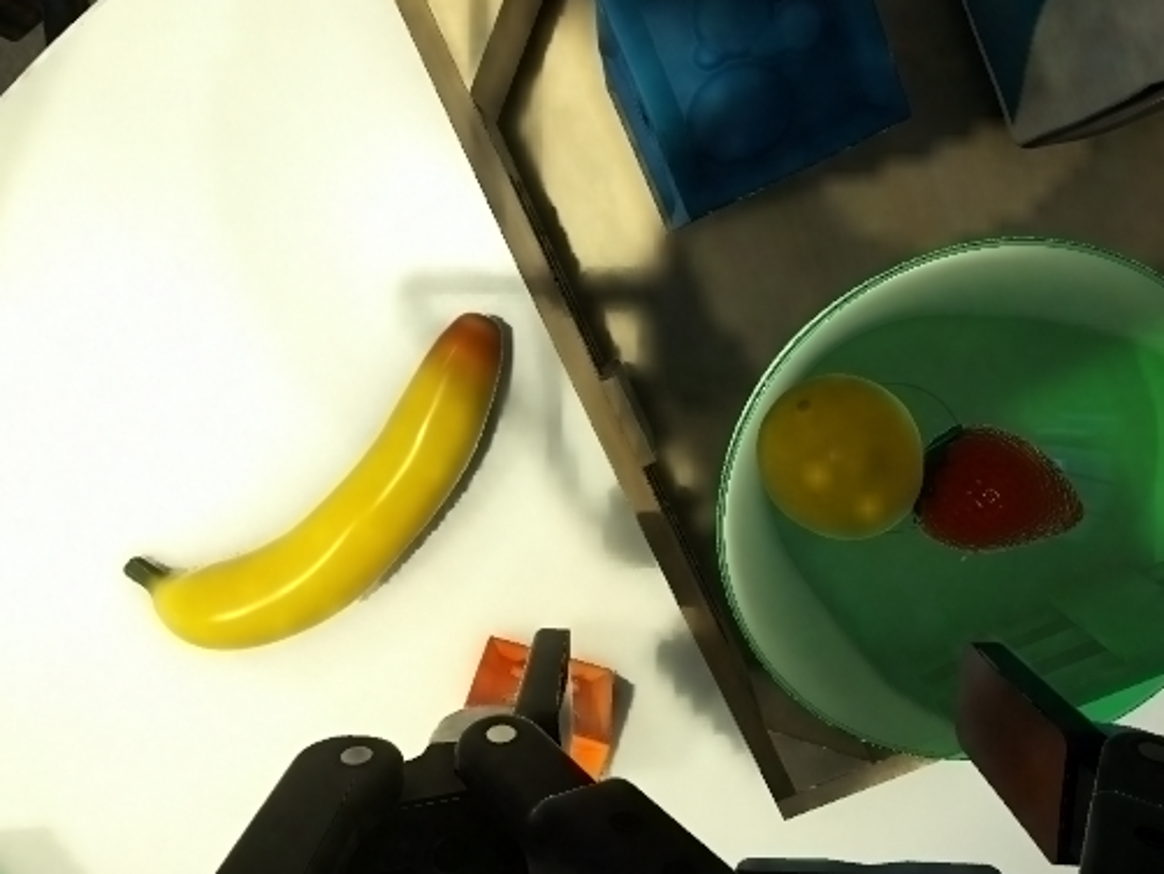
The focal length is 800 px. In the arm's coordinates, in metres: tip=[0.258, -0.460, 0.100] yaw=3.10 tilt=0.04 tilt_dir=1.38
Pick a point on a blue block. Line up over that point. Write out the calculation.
Blue block: pixel (754, 96)
Spot straight below the gripper: (722, 554)
Error right in the picture ≈ -0.001 m
Error up in the picture ≈ 0.116 m
Picture right, in the arm's axes = (cos(yaw), sin(yaw)) = (cos(3.10), sin(3.10)) = (-0.999, 0.042)
Picture up, in the arm's axes = (-sin(yaw), cos(yaw)) = (-0.042, -0.999)
Move = error right · picture right + error up · picture up = -0.001 · (-0.999, 0.042) + 0.116 · (-0.042, -0.999) = (-0.004, -0.116) m
Goal = tip + move = (0.258, -0.460) + (-0.004, -0.116) = (0.254, -0.576) m
Length of the move = √((-0.004)² + (-0.116)²) = 0.116 m
Lined up before moving (within 0.02 m)? 0.116 ≥ 0.02, so no
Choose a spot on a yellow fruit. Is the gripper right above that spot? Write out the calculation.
Yellow fruit: pixel (838, 448)
Spot straight below the gripper: (722, 554)
Error right in the picture ≈ 0.037 m
Error up in the picture ≈ 0.025 m
Picture right, in the arm's axes = (cos(yaw), sin(yaw)) = (cos(3.10), sin(3.10)) = (-0.999, 0.042)
Picture up, in the arm's axes = (-sin(yaw), cos(yaw)) = (-0.042, -0.999)
Move = error right · picture right + error up · picture up = 0.037 · (-0.999, 0.042) + 0.025 · (-0.042, -0.999) = (-0.038, -0.023) m
Goal = tip + move = (0.258, -0.460) + (-0.038, -0.023) = (0.220, -0.483) m
Length of the move = √((-0.038)² + (-0.023)²) = 0.044 m
Lined up (within 0.02 m)? 0.044 ≥ 0.02, so no
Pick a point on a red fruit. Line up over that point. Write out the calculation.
Red fruit: pixel (988, 506)
Spot straight below the gripper: (722, 554)
Error right in the picture ≈ 0.091 m
Error up in the picture ≈ 0.005 m
Picture right, in the arm's axes = (cos(yaw), sin(yaw)) = (cos(3.10), sin(3.10)) = (-0.999, 0.042)
Picture up, in the arm's axes = (-sin(yaw), cos(yaw)) = (-0.042, -0.999)
Move = error right · picture right + error up · picture up = 0.091 · (-0.999, 0.042) + 0.005 · (-0.042, -0.999) = (-0.091, -0.001) m
Goal = tip + move = (0.258, -0.460) + (-0.091, -0.001) = (0.167, -0.461) m
Length of the move = √((-0.091)² + (-0.001)²) = 0.091 m
Lined up before moving (within 0.02 m)? 0.091 ≥ 0.02, so no
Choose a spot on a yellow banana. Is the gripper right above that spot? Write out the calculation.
Yellow banana: pixel (444, 432)
Spot straight below the gripper: (722, 554)
Error right in the picture ≈ -0.091 m
Error up in the picture ≈ 0.021 m
Picture right, in the arm's axes = (cos(yaw), sin(yaw)) = (cos(3.10), sin(3.10)) = (-0.999, 0.042)
Picture up, in the arm's axes = (-sin(yaw), cos(yaw)) = (-0.042, -0.999)
Move = error right · picture right + error up · picture up = -0.091 · (-0.999, 0.042) + 0.021 · (-0.042, -0.999) = (0.090, -0.025) m
Goal = tip + move = (0.258, -0.460) + (0.090, -0.025) = (0.348, -0.485) m
Length of the move = √(0.090² + (-0.025)²) = 0.093 m
Lined up (within 0.02 m)? 0.093 ≥ 0.02, so no
